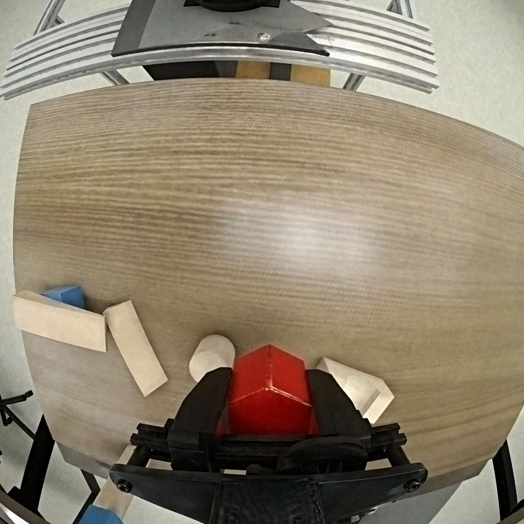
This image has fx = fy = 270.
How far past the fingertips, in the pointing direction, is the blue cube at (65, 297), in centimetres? Roughly 5.5 cm ahead of the tips.
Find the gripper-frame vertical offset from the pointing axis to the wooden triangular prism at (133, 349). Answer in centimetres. You'd move 1.6 cm down.
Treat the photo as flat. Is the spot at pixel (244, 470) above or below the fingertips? In the photo, the spot at pixel (244, 470) is below the fingertips.
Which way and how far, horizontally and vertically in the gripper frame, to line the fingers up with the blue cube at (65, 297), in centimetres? Shift 16.2 cm to the left and 2.5 cm up.
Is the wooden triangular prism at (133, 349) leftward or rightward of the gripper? Left, that's it.
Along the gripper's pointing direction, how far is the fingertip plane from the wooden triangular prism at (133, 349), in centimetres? It's 6.5 cm.
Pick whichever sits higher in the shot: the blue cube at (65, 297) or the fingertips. The blue cube at (65, 297) is higher in the shot.
